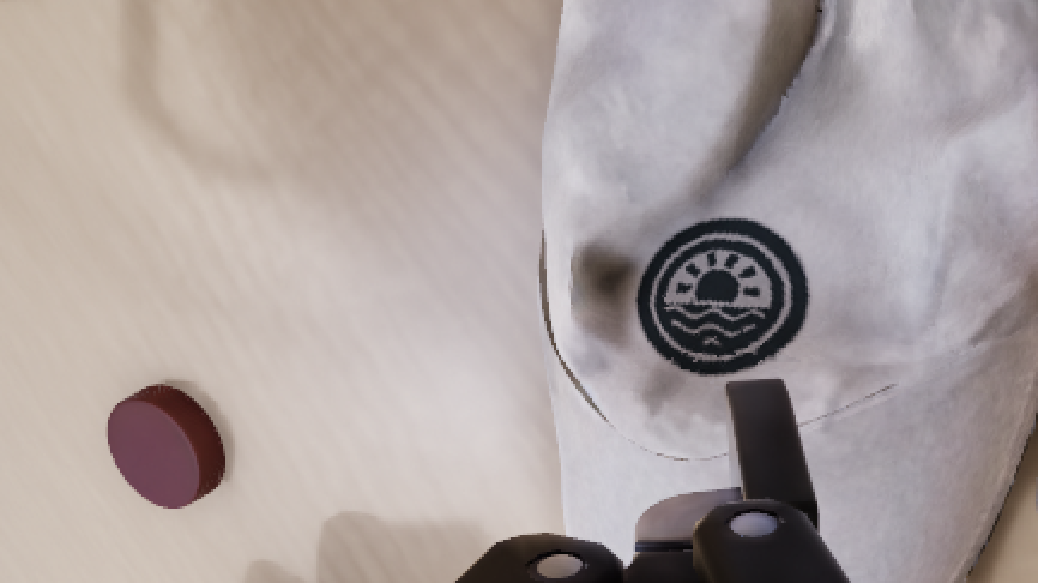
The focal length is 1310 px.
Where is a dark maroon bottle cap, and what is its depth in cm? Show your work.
Pixel: (164, 437)
Edge pixels: (138, 391), (194, 502)
Size in pixels = sqrt((194 - 138)^2 + (502 - 391)^2) = 124 px
Real size ≈ 4.0 cm
Depth = focal length * real size / size in pixels = 1310 * 4.0 / 124 = 42.3 cm
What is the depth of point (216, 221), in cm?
39.1
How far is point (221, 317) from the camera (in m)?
0.405
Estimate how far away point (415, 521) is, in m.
0.402
